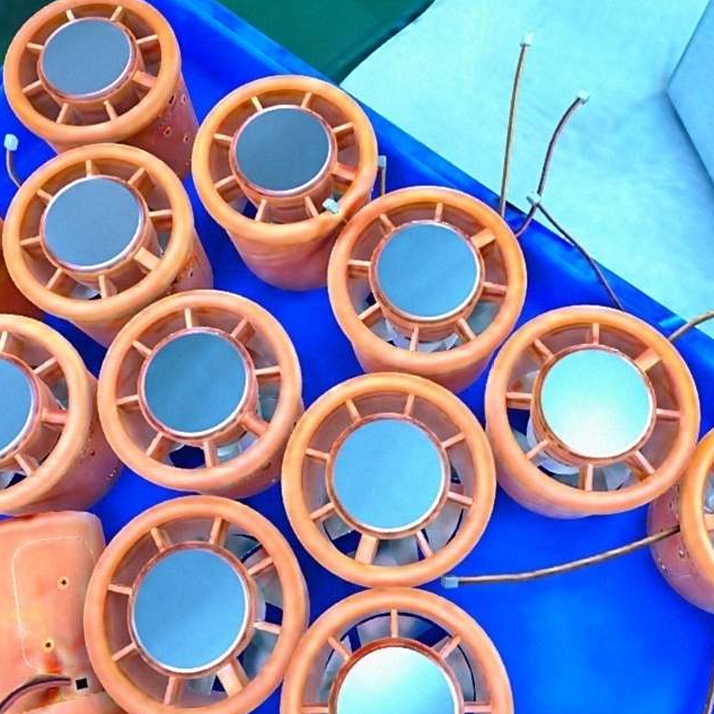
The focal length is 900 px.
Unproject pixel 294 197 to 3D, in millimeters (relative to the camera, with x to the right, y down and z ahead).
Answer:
(-19, -48, 266)

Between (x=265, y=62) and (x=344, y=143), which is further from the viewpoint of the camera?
(x=265, y=62)

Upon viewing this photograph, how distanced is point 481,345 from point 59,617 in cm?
13.5

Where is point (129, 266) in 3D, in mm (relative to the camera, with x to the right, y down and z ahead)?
(-68, -27, 267)

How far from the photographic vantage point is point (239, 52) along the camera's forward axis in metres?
0.32

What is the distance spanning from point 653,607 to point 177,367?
162mm

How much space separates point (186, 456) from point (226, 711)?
96 mm

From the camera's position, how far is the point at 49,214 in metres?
0.27

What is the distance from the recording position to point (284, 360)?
25.2 centimetres

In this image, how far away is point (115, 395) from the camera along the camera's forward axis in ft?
0.83

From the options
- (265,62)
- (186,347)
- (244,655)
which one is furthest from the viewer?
(265,62)

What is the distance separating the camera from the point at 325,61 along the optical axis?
0.51 m

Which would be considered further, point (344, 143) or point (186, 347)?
point (344, 143)

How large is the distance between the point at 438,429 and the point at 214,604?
84 mm

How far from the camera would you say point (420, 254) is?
0.842 feet

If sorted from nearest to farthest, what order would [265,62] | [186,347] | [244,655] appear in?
[186,347] < [244,655] < [265,62]

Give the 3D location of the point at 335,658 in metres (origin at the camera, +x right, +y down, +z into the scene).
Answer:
(-0.006, 0.088, 0.272)

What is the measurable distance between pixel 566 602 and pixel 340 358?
0.11 meters

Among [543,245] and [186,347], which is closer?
[186,347]

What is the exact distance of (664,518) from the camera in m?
0.27

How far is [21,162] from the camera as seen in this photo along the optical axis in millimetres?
337

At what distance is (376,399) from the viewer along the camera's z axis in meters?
0.26

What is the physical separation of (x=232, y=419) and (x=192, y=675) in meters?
0.07
